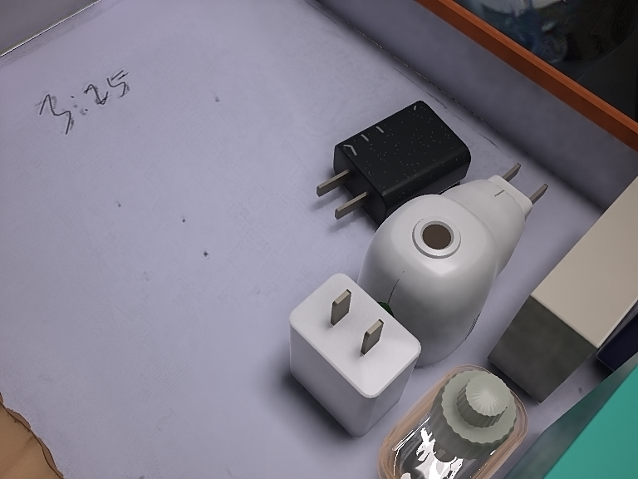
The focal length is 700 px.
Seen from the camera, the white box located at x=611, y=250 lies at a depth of 21 centimetres.
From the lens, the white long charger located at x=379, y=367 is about 20 centimetres away.
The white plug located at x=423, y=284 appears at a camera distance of 21 centimetres.
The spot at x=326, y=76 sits 31 centimetres from the camera.
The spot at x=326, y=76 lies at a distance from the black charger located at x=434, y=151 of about 7 centimetres.
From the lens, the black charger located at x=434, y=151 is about 27 centimetres away.
